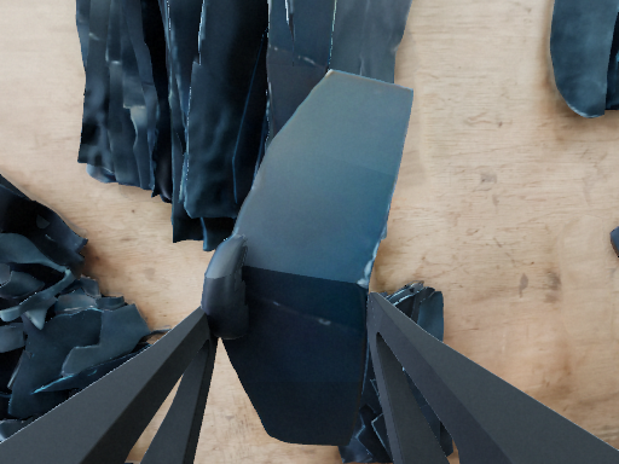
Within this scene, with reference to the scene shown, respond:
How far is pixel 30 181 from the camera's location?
0.24m

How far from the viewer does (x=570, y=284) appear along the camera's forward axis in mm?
285

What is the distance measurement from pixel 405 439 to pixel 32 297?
11.09 inches

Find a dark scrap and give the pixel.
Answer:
(35,375)

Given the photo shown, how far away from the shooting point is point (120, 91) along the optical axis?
195mm

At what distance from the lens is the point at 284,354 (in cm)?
12.0

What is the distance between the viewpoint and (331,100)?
13.1 cm

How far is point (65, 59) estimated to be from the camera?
0.22m

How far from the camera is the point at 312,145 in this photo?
0.12 m

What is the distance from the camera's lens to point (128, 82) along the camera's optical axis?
0.634 ft

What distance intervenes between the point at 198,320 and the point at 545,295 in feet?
1.10

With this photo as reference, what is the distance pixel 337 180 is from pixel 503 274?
246 mm

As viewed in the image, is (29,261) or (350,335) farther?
(29,261)

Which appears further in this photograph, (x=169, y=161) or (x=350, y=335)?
(x=169, y=161)

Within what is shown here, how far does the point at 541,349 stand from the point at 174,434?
14.23 inches

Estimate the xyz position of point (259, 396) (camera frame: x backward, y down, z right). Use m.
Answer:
(-0.129, 0.074, -0.022)

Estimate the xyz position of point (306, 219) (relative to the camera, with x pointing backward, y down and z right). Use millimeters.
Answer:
(-114, -5, -1)

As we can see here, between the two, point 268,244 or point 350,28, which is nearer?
point 268,244
